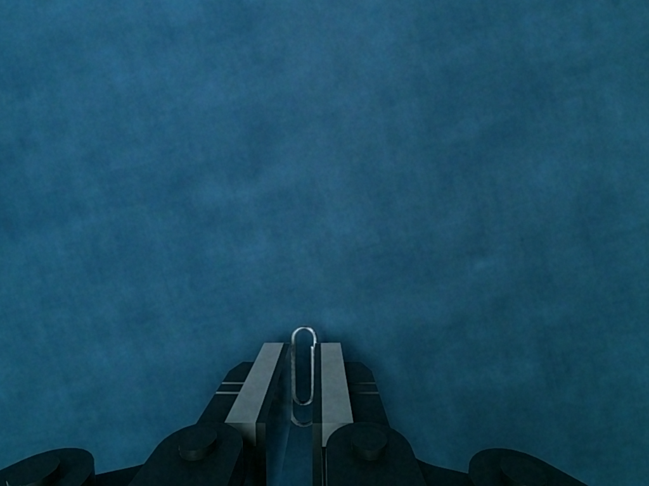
1. Length of the straight line joining the paper clip at (293,392) and the point at (340,397)?
34 mm
2. Length of the straight line joining the point at (39,478) and the point at (215,398)?
31 mm
3. Length of the straight line joining the point at (284,350) and the point at (266,343)?
6 mm
4. Length of the straight line joining the point at (357,411) and the point at (64,476)?
45 mm
5. Identify whichever of the point at (357,411) and the paper clip at (293,392) lies farther from the camera.
the paper clip at (293,392)
6. Order the point at (64,476) and the point at (266,343) by distance to the camera: which is closest?
the point at (64,476)
7. what is distance of the point at (39,478) to the camera
41 mm
8. i need the depth for the point at (340,397)
63 mm
